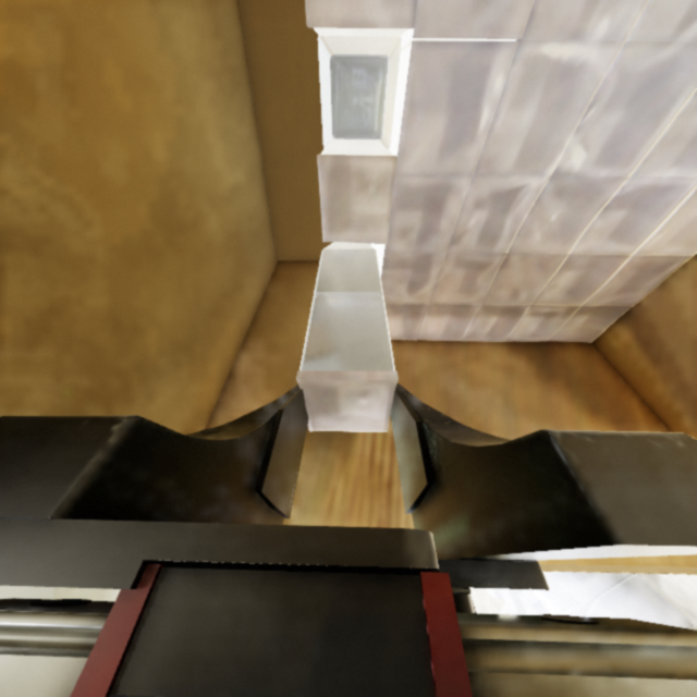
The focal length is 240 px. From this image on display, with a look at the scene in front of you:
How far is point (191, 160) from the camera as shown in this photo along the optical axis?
0.521ft

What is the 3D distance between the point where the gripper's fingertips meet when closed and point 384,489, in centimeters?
9.2

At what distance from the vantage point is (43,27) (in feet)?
0.261

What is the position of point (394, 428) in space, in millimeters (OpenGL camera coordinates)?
(25, -43, -129)

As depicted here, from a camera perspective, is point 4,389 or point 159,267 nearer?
point 4,389

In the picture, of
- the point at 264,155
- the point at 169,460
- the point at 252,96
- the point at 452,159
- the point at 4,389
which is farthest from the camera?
the point at 264,155

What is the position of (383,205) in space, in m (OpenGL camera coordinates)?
(0.024, 0.098, -0.163)

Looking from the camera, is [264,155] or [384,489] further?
[264,155]

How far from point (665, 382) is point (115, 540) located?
0.343 m

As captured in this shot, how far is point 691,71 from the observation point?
11.6cm

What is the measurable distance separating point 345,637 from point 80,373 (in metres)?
0.138

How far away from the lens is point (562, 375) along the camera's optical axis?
23.7cm

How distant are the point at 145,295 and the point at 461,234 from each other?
8.26 inches

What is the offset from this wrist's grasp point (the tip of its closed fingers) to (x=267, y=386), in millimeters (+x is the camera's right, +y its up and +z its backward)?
(-79, -17, -89)

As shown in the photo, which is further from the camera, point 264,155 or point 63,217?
point 264,155

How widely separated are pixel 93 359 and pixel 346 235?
0.160 meters

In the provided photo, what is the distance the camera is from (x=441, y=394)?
22.3 centimetres

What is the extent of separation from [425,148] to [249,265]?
0.210m

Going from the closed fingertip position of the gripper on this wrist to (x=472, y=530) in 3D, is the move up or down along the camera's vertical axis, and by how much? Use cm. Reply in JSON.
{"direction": "down", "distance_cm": 2.1}

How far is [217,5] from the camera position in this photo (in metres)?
0.175

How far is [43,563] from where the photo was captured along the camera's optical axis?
0.023m

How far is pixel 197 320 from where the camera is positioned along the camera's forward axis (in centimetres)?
18.0

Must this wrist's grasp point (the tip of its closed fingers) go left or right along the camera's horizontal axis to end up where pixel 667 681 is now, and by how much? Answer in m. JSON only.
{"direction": "right", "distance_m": 0.029}

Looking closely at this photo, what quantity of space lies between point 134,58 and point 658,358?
0.412 meters

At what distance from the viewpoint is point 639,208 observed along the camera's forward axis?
16.4 cm

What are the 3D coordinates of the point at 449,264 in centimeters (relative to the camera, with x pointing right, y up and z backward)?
(8.4, 7.0, -19.7)

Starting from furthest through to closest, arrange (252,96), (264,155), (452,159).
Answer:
(264,155)
(252,96)
(452,159)
